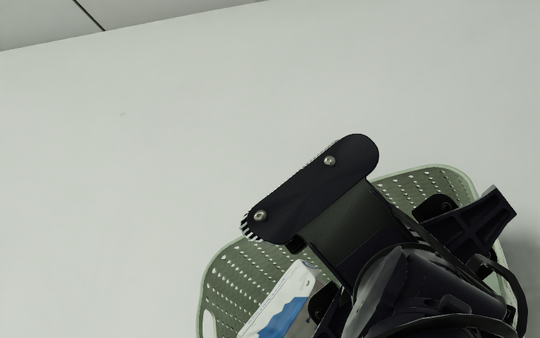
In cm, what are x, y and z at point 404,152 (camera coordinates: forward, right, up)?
(100.8, 10.5, 1.3)

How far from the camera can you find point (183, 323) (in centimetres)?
102.8

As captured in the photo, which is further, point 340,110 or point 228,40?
point 228,40

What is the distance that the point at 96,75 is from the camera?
3.949 feet

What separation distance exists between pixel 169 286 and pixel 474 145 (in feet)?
0.89

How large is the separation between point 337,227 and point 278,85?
0.42 m

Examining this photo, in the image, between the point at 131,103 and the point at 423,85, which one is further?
the point at 131,103

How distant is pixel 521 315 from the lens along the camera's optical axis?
0.68m

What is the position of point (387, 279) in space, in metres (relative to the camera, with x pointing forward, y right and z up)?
(0.561, 0.051, -0.048)

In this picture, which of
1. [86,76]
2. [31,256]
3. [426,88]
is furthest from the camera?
[86,76]

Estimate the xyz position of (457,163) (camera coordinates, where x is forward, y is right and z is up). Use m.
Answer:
(0.981, 0.142, 0.005)

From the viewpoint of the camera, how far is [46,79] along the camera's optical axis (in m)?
1.23

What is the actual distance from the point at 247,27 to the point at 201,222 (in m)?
0.19

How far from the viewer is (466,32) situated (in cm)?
103.4

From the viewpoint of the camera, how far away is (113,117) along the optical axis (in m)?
1.17

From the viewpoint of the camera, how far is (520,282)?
35.92 inches

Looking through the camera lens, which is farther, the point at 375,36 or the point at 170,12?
the point at 170,12

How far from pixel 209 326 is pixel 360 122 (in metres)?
0.20

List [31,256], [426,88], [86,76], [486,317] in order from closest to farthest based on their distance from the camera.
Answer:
[486,317] → [426,88] → [31,256] → [86,76]

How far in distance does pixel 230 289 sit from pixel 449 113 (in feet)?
0.73

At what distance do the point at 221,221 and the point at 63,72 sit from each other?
0.869 feet

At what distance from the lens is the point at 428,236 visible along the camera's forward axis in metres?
0.66

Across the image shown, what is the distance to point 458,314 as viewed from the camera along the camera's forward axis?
20.96 inches
